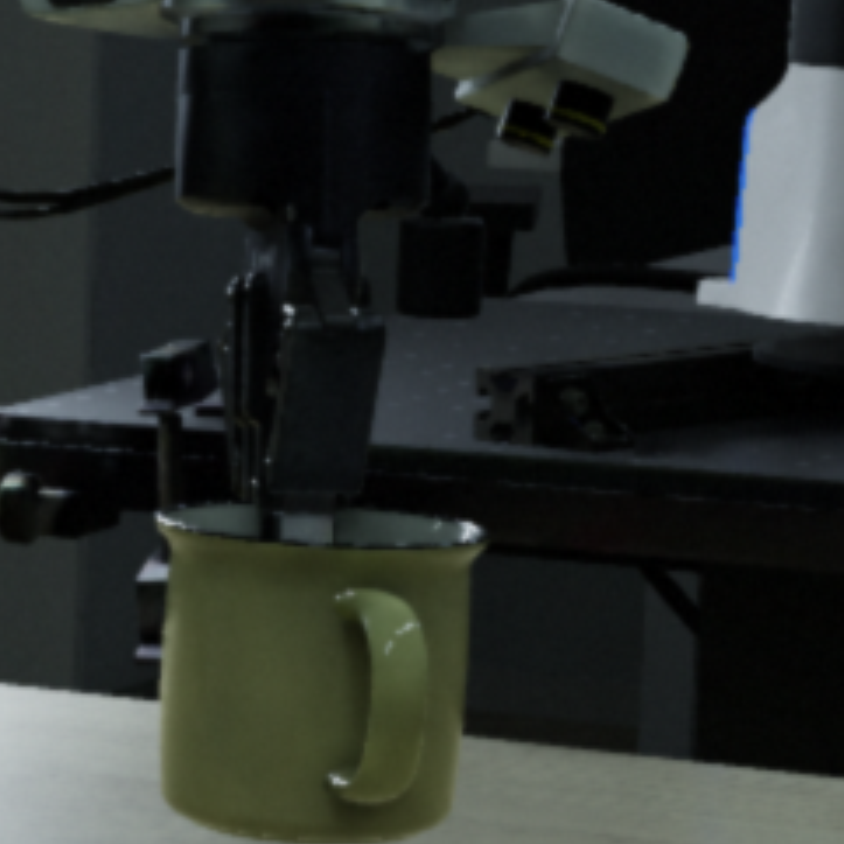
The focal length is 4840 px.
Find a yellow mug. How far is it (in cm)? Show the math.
Location: (334, 691)
Edges: (161, 669), (465, 678)
Apparent size = sqrt((465 - 161)**2 + (678 - 669)**2) = 304 px
Physical size ~ 8.6 cm
Depth = focal length * physical size / apparent size = 4840 * 8.6 / 304 = 136.9 cm
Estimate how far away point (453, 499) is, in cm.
194.7
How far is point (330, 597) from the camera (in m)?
1.34
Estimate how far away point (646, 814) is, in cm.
158.5
